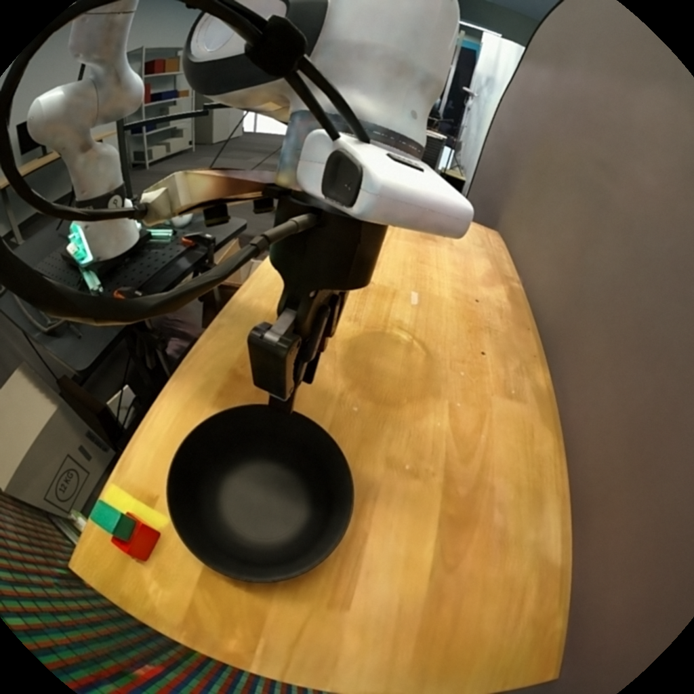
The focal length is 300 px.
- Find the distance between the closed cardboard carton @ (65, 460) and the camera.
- Maybe 62.3 cm.
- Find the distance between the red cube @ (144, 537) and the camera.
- Maybe 21.2 cm.
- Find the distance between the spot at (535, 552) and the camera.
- Maybe 27.3 cm.
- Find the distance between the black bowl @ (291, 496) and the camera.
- Maybe 29.2 cm.
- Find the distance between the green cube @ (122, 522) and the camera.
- Maybe 18.8 cm.
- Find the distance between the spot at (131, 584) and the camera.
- Maybe 18.6 cm.
